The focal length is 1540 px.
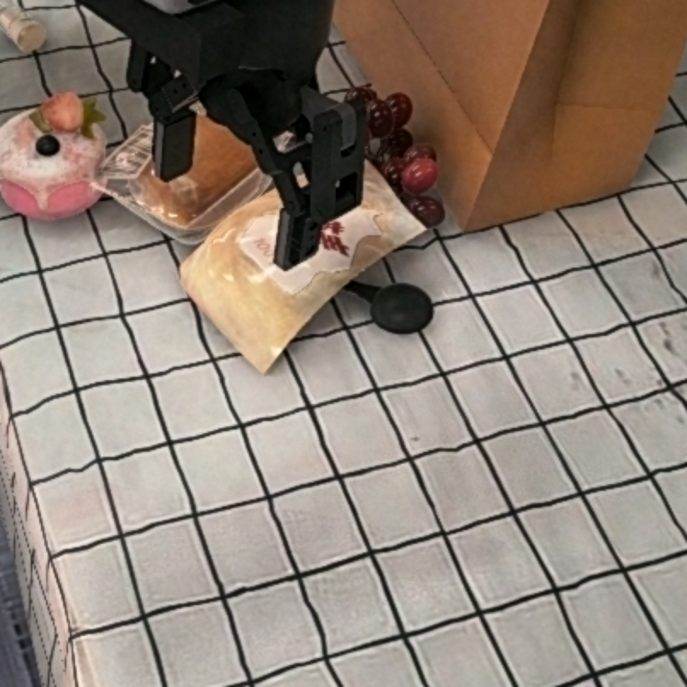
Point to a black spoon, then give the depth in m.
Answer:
(398, 307), 0.856 m

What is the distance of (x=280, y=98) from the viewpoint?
0.720 m

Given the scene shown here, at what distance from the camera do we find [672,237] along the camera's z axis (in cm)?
91.2

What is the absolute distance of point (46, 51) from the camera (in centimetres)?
100.8

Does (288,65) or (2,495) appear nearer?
(288,65)

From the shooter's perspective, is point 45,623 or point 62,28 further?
point 62,28

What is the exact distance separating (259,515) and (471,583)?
0.111 m

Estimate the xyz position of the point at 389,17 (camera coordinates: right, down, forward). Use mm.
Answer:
(29, -203, 961)

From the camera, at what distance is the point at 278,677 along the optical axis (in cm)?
71.9

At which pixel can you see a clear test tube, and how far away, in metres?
[0,11], 1.009 metres

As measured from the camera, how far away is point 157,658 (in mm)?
723

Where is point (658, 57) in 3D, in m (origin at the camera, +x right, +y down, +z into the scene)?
(0.176, -0.160, 0.862)

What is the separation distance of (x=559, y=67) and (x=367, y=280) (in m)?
0.162

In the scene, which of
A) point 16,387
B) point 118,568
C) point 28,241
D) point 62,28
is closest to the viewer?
point 118,568

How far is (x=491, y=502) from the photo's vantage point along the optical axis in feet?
2.580

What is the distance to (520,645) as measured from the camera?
733mm

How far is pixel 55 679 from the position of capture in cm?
83.0

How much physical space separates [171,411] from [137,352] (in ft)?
0.151

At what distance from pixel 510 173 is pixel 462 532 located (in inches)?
9.02
